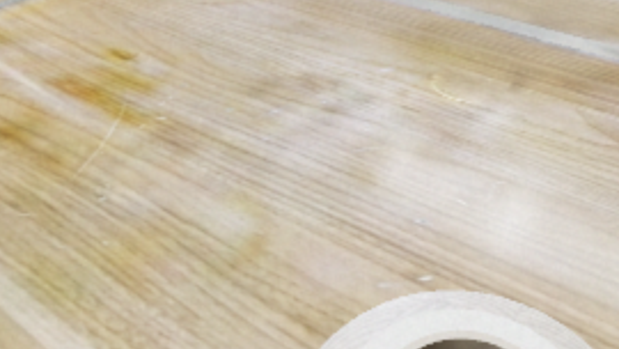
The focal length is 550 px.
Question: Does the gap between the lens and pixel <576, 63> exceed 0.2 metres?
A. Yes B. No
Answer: A. Yes

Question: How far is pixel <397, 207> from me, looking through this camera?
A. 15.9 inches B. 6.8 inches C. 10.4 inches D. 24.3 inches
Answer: C. 10.4 inches

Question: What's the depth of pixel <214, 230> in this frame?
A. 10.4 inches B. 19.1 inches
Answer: A. 10.4 inches

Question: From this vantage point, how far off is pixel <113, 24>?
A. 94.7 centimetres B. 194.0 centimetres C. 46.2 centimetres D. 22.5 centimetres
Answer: C. 46.2 centimetres

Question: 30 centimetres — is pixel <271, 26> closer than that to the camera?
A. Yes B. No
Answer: B. No

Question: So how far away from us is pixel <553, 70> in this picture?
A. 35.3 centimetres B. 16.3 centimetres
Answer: A. 35.3 centimetres

